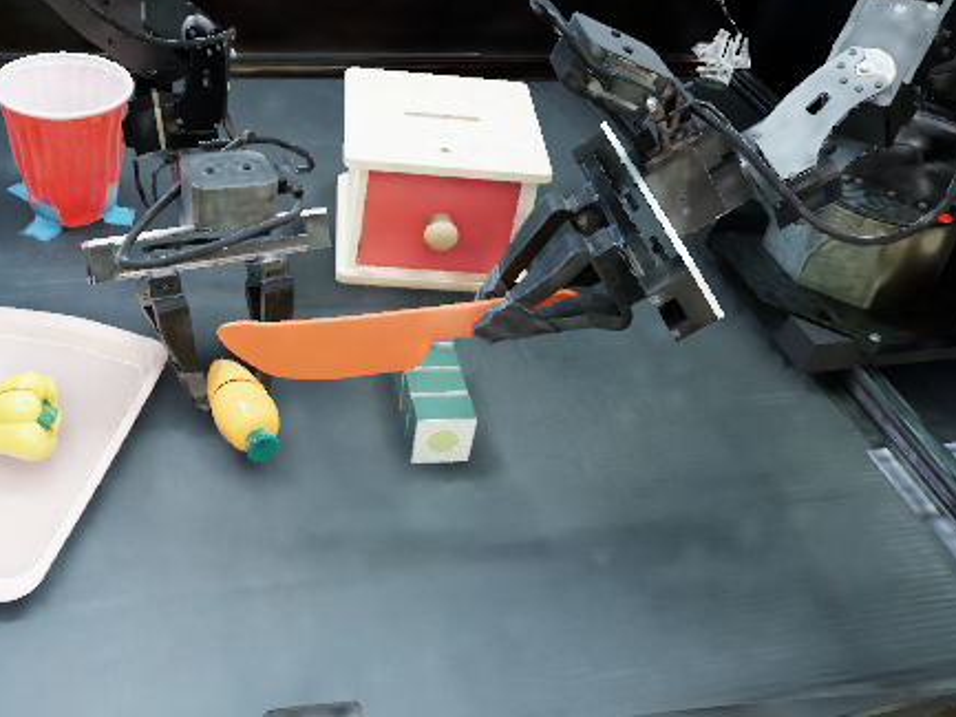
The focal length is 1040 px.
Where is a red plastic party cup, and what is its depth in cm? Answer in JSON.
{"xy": [49, 106], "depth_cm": 81.6}
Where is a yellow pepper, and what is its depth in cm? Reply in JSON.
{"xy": [12, 431], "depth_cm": 58.3}
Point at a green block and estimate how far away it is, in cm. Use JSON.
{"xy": [440, 384], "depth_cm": 65.5}
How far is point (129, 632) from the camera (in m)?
0.533
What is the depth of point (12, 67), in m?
0.778
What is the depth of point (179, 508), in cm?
60.1
